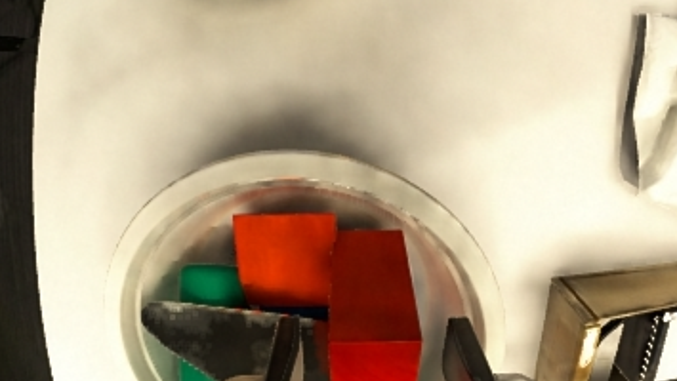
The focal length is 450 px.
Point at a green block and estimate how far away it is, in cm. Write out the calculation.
Location: (197, 279)
Endpoints: (214, 306), (217, 264)
Size in pixels = √((217 − 214)² + (306 − 264)²) = 42 px
Actual size ≈ 1.7 cm
Depth = focal length × actual size ÷ size in pixels = 450 × 1.7 ÷ 42 = 18.2 cm
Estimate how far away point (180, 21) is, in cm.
18.5
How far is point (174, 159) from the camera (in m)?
0.199
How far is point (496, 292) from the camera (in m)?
0.144
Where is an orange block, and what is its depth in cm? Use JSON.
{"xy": [281, 273], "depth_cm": 17.4}
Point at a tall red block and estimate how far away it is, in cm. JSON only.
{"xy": [384, 360], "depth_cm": 13.0}
